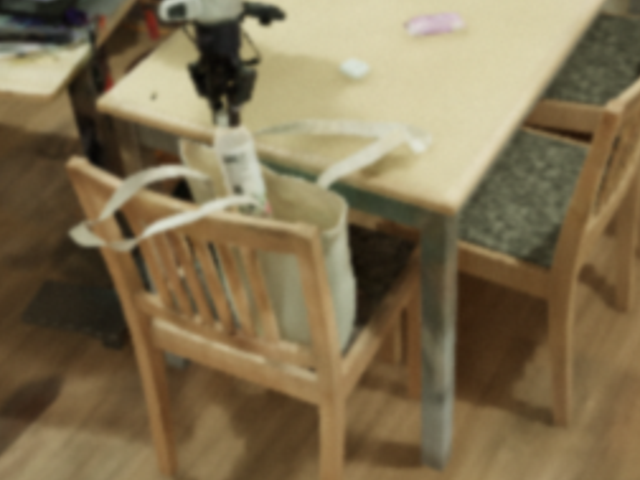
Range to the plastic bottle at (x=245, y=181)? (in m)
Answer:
1.91 meters
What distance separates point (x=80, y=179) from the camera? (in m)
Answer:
1.94 meters
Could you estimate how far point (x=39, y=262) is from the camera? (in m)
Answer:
3.06 meters
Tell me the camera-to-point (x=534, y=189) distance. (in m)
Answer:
2.47 meters
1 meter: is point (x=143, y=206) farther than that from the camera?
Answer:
yes
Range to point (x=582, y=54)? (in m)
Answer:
2.84 meters
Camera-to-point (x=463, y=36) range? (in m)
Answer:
2.33 meters
